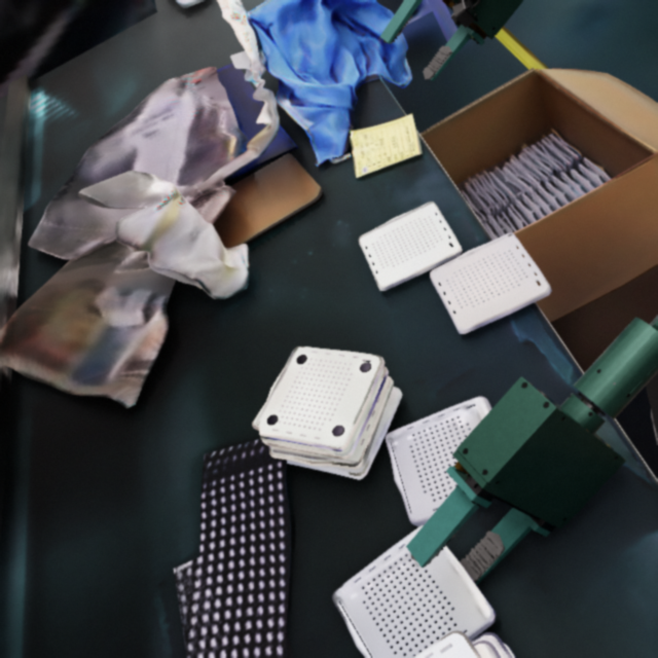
Prompt: So how far away from us is the white tray at (424,222) in this picture?
A) 1.781 meters
B) 1.054 meters
Response: B

Prompt: Give me the depth of point (298,445).
A) 0.401 meters
B) 0.836 meters
Response: B

Prompt: Which one is closer up, point (413,331) or point (453,484)?
A) point (413,331)
B) point (453,484)
Response: B

